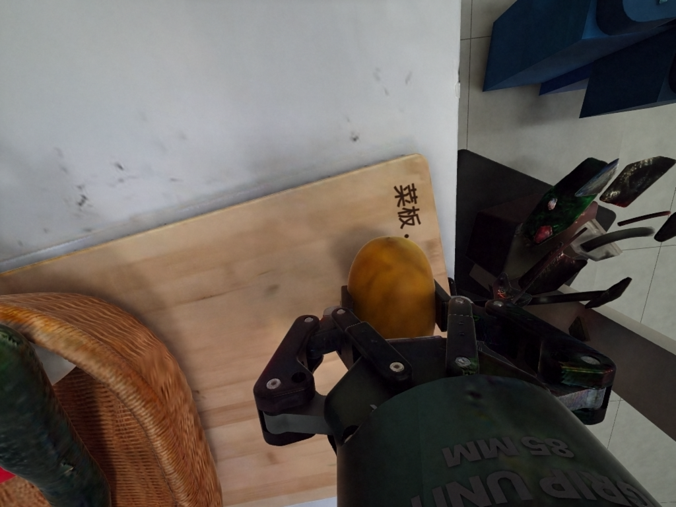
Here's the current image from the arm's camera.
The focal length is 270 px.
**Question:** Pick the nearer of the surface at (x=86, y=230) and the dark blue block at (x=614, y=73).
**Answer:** surface at (x=86, y=230)

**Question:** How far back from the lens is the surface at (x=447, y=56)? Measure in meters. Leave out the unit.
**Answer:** 0.207

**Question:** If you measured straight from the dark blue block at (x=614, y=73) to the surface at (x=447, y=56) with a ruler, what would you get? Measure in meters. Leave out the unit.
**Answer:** 0.564

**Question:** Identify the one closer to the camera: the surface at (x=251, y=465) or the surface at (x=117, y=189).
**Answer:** surface at (x=117, y=189)

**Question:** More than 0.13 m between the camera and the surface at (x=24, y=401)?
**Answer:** Yes

